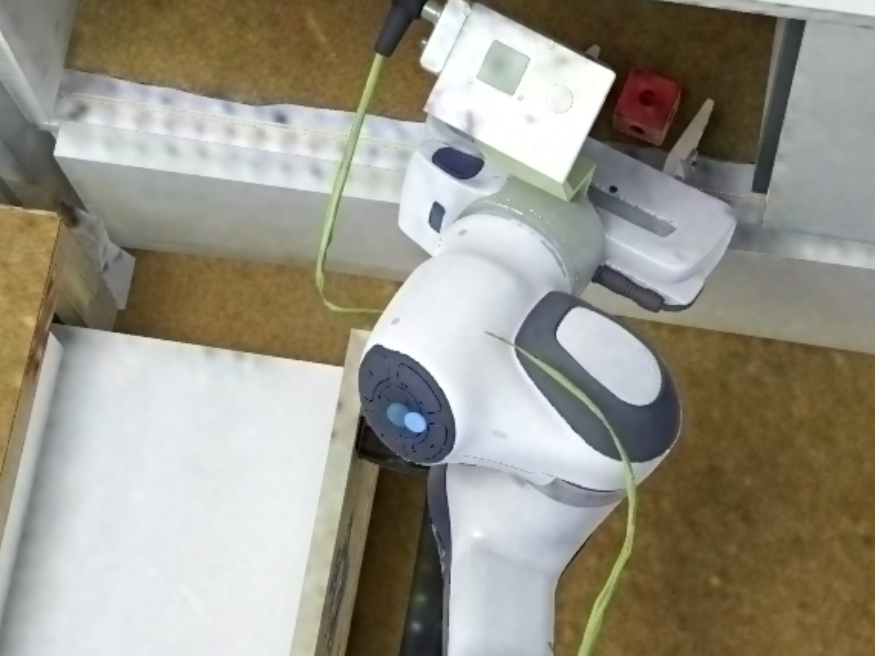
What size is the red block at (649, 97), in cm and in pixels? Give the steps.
Actual size: about 4.3 cm
Opposite edges: (635, 136), (658, 76)
Apparent size = sqrt((658 - 635)^2 + (136 - 76)^2) = 64 px
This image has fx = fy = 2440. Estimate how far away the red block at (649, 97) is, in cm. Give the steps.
Distance = focal length * actual size / apparent size = 2440 * 4.3 / 64 = 163.9 cm
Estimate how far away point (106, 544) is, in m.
1.69
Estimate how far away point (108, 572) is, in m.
1.68
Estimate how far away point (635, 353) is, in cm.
138.0
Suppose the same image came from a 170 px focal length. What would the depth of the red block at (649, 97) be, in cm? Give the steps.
Distance = focal length * actual size / apparent size = 170 * 4.3 / 64 = 11.4 cm
